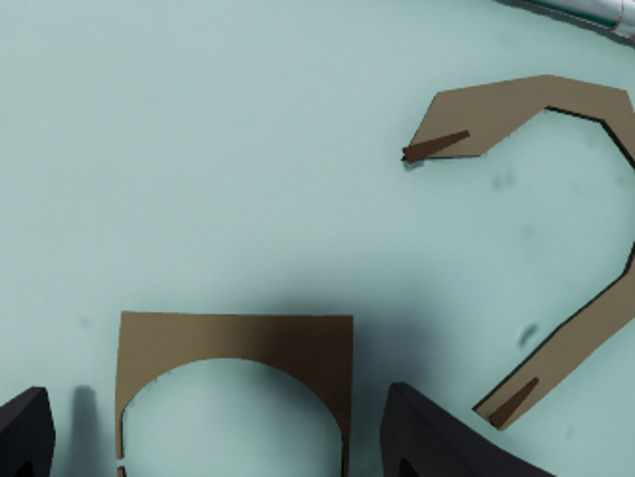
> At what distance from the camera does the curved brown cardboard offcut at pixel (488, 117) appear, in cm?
It's about 13.7 cm away.
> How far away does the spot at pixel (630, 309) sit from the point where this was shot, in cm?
About 13.6 cm.
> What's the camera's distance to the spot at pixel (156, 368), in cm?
The camera is 12.5 cm from the spot at pixel (156, 368).
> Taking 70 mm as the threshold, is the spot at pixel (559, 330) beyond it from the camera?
Yep.
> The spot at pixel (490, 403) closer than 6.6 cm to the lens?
Nope.
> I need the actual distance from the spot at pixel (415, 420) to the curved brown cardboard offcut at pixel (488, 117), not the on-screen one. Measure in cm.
7.4 cm
